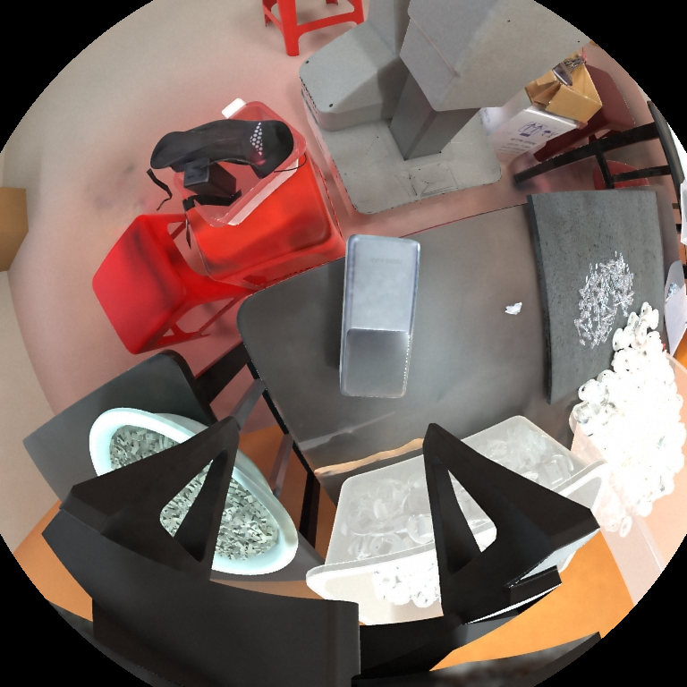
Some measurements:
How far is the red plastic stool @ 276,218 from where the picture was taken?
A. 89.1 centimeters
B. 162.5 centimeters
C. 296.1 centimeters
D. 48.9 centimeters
D

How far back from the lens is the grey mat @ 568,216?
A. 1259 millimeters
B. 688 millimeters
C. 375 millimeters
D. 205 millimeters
D

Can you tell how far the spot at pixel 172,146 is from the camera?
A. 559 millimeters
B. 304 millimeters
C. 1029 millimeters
B

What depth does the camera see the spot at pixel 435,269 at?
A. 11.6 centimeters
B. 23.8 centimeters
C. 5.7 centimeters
B

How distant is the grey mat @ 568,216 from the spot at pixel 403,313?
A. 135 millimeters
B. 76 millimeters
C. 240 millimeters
C

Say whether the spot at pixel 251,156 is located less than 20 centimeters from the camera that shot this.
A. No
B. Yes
A

